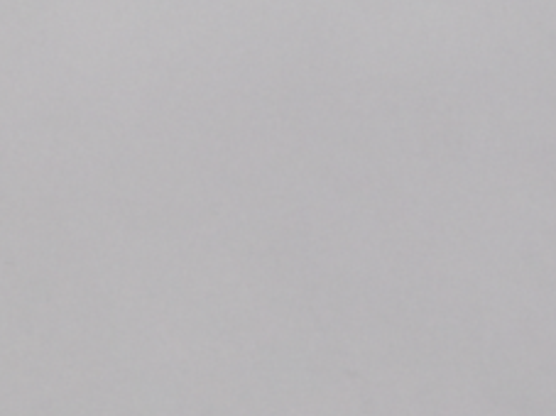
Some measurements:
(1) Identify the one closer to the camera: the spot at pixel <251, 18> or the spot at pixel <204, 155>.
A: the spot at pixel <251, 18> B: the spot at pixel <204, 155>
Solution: B: the spot at pixel <204, 155>
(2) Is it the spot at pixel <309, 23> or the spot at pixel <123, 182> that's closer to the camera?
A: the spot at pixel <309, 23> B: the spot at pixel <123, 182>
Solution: B: the spot at pixel <123, 182>
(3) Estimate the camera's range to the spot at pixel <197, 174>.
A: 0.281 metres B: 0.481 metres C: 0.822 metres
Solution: A: 0.281 metres
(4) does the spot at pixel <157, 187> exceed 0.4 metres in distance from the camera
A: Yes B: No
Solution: B: No
